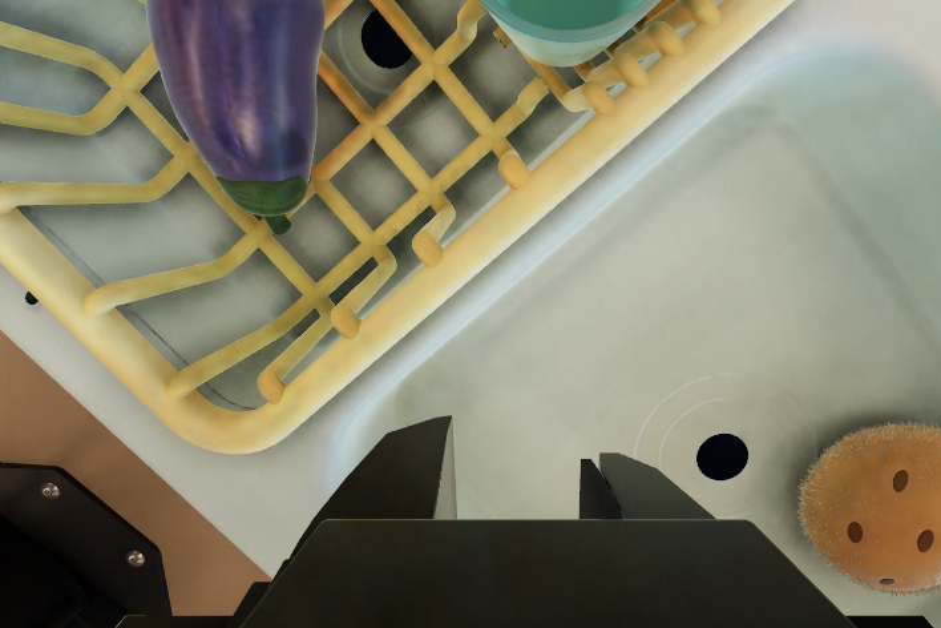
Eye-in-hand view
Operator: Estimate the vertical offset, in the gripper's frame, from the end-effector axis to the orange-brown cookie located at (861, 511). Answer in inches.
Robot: down: 1.6 in
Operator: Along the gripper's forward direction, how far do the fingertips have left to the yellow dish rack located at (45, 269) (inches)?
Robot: 1.1 in
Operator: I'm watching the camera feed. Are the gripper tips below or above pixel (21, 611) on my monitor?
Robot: above
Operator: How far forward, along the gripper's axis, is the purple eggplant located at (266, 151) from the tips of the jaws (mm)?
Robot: 49 mm
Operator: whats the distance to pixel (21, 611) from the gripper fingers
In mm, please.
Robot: 266 mm
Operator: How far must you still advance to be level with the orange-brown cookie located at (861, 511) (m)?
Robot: 0.051 m
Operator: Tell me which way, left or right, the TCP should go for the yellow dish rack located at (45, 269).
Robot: left
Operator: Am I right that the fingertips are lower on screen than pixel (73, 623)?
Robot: nope
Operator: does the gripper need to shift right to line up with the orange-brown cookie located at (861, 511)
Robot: yep
